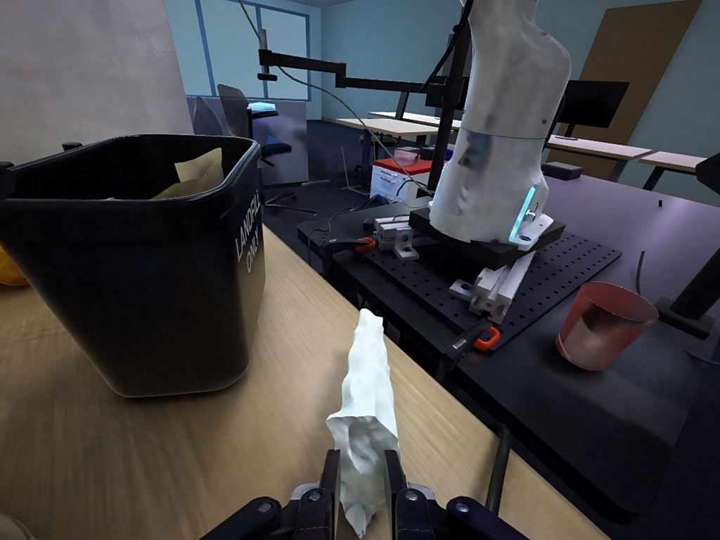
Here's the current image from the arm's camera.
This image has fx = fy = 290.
I want to know how far the white crumpled paper at pixel <362, 476> is from the camera. A rough figure will do. Answer in a sentence.
In this image, the depth of the white crumpled paper at pixel <362, 476> is roughly 16 cm.
What's the range from the camera to point <550, 410>? A rough figure will do. Answer in a sentence.
Along the camera's viewing axis, point <550, 410> is 29 cm out.
What's the distance to the black bin at pixel <140, 319> from the camera position? A rough figure will do. Answer in a sentence.
Measured from the camera, the black bin at pixel <140, 319> is 17 cm away.
From this vantage point, how far off is point <367, 361>? A rough figure will do. Answer in a sentence.
The range from the camera to point <367, 361> is 19 cm.
So how far away from us is the black power cord at pixel <498, 463> in this picture? A rough figure will do. Answer in a sentence.
From the lens, the black power cord at pixel <498, 463> is about 18 cm away.
